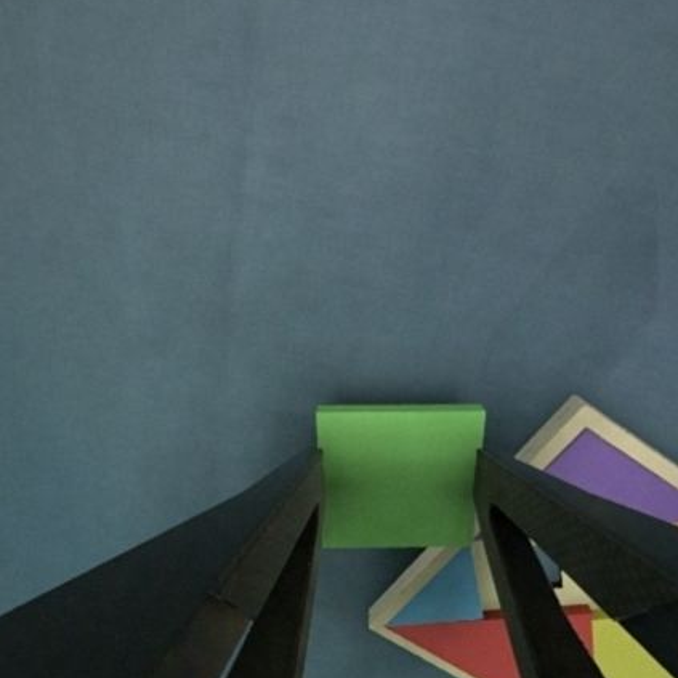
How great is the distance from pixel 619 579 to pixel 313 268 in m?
0.099

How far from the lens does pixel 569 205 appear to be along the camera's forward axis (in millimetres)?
91

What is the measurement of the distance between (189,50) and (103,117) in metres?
0.034

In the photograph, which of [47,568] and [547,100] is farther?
[47,568]

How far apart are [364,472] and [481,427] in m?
0.033

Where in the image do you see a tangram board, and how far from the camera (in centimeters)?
(566, 425), 10.3 centimeters

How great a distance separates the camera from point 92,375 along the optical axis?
14.0cm

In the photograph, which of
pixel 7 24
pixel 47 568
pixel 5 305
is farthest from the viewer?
pixel 47 568

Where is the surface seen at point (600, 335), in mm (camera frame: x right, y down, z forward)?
(85, -1, 100)

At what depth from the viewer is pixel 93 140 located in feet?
0.368

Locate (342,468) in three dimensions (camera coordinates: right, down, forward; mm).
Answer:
(2, 34, 89)

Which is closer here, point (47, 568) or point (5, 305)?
point (5, 305)

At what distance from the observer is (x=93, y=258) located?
4.91 inches

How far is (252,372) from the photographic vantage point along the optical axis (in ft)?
0.416

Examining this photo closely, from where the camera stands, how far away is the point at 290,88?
0.318ft

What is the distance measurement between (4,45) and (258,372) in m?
0.121

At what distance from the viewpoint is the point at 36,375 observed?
0.475 feet

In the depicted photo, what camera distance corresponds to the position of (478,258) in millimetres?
100
